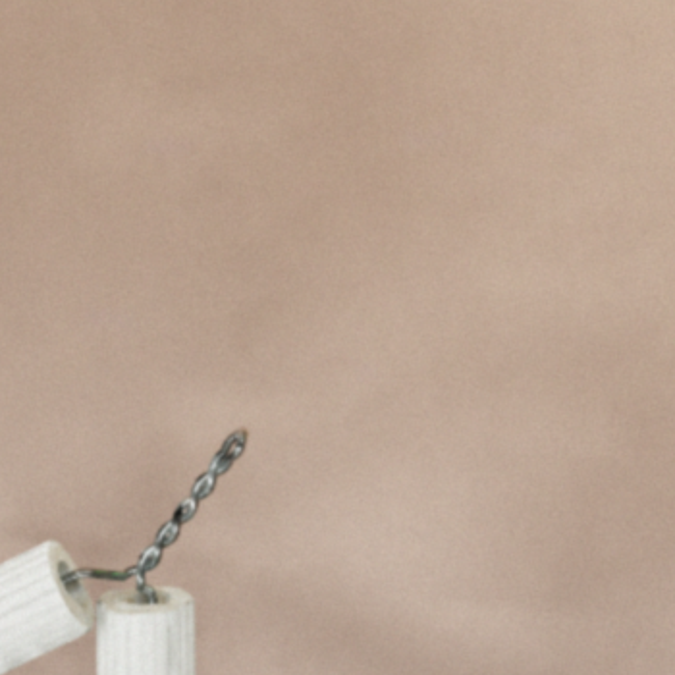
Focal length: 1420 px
The direct distance between the surface at (585, 529) and the surface at (201, 259) works out to 3 in.
Relative to the camera, the surface at (292, 269) sits at a depth of 8 in.
In camera coordinates, the surface at (585, 529) has a depth of 8 in.
In the real scene, the surface at (612, 596) and the surface at (116, 10) are separated by 4 in, point to point.
The estimated depth of the surface at (450, 550) from the camera is 8 in.
The actual distance between the surface at (450, 550) and the surface at (292, 269) is close to 2 in.
